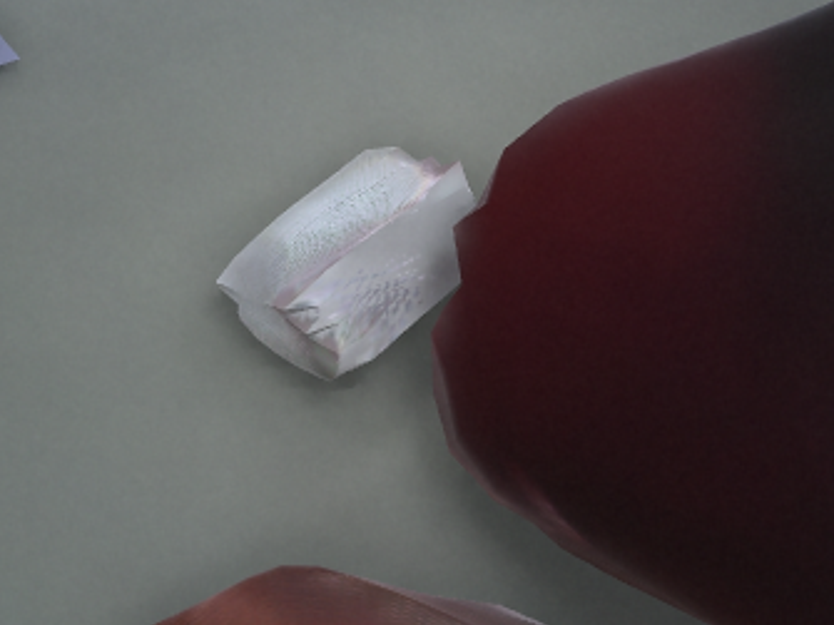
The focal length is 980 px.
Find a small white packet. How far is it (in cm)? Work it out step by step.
Pixel: (402, 235)
Endpoints: (262, 343), (462, 168)
Apparent size = √((462 − 262)² + (343 − 168)²) = 266 px
Actual size ≈ 5.4 cm
Depth = focal length × actual size / apparent size = 980 × 5.4 / 266 = 19.9 cm
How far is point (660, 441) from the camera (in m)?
0.141
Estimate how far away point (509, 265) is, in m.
0.169
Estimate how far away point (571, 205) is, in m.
0.165
